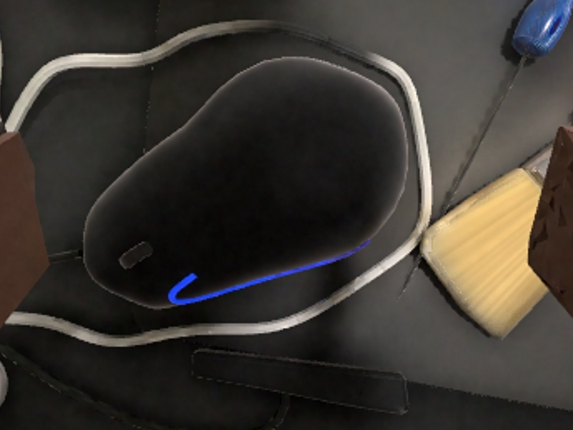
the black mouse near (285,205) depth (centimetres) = 14.6
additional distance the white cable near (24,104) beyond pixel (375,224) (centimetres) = 2.6
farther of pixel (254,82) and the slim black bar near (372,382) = slim black bar near (372,382)
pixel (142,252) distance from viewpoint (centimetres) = 15.6
